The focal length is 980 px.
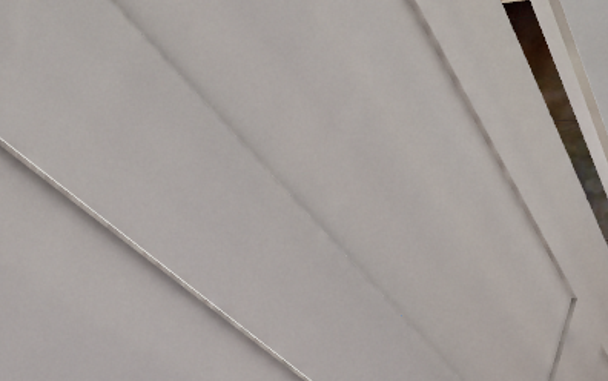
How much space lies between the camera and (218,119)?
0.619 meters

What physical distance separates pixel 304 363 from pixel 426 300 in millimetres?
219

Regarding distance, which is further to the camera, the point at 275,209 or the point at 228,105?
the point at 275,209

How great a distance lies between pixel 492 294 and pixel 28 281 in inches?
25.84

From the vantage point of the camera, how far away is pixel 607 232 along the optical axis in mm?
2124

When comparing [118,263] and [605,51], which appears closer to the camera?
[118,263]

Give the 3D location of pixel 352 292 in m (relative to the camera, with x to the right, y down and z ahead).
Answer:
(0.039, 0.083, 0.789)

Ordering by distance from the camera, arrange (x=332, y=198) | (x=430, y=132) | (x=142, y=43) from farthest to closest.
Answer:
(x=430, y=132), (x=332, y=198), (x=142, y=43)

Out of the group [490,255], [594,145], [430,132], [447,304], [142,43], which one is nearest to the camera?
[142,43]

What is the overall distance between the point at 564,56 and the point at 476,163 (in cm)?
16.0

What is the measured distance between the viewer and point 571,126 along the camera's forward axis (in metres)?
2.286

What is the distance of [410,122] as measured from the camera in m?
0.855

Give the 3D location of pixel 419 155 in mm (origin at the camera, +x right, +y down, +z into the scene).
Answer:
(104, -31, 878)

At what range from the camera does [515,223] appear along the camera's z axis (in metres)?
1.096

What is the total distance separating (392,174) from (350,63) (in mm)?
122

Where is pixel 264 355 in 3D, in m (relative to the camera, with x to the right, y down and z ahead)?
(-0.028, 0.120, 0.707)

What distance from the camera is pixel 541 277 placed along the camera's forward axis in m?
1.192

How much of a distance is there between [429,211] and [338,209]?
164 mm

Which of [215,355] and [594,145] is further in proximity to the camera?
[594,145]

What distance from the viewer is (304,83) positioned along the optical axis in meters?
0.709

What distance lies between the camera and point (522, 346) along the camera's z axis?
1.166 m

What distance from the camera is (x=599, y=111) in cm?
108.2

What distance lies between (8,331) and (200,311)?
0.158 m
